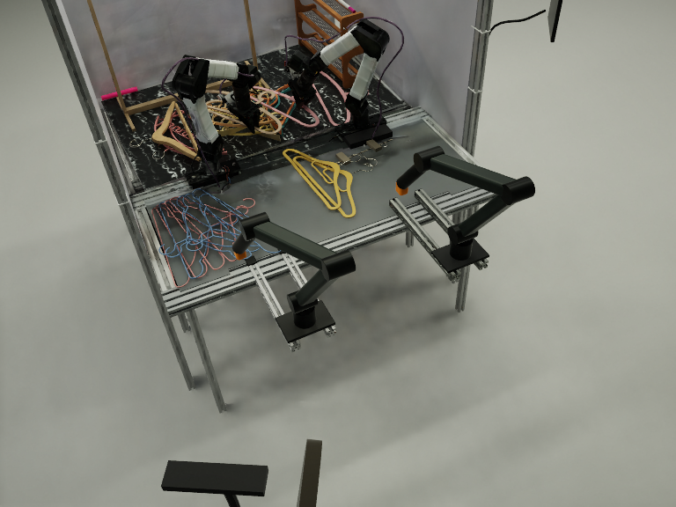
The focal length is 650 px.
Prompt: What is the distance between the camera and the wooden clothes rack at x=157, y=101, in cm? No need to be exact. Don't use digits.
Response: Two hundred seventy-three centimetres.

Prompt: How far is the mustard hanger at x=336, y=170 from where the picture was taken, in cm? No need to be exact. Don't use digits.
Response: Two hundred thirty-six centimetres.

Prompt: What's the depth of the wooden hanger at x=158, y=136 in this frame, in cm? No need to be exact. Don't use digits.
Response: Two hundred fifty-two centimetres.

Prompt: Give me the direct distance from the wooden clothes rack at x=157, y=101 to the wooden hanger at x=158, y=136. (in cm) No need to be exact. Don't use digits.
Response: Thirty centimetres.

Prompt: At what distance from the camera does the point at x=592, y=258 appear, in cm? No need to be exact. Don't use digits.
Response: Three hundred five centimetres.

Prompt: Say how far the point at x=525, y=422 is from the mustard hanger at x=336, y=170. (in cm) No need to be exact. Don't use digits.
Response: One hundred twenty centimetres.

